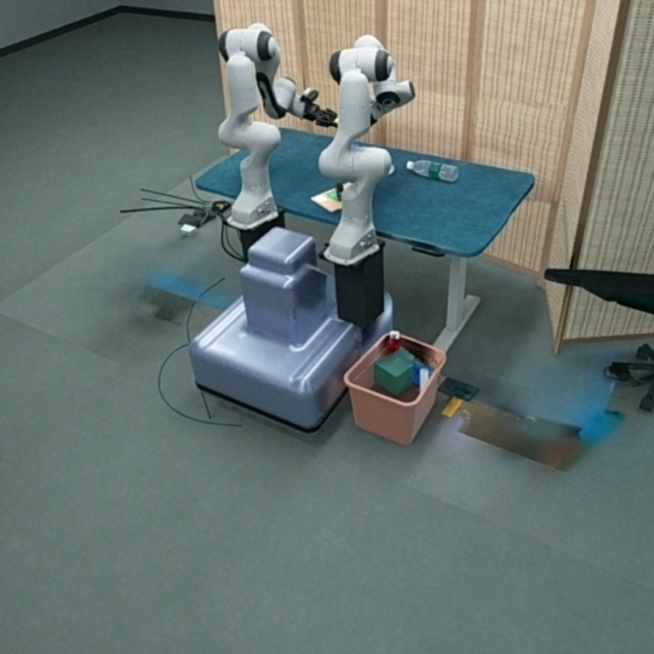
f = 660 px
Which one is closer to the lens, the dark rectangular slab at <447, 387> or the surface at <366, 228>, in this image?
The surface at <366, 228>.
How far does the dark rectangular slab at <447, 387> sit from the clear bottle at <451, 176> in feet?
3.0ft.
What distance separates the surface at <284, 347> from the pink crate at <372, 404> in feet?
1.4ft.
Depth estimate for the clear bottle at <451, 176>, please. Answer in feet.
9.5ft.
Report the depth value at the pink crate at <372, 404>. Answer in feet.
8.6ft.
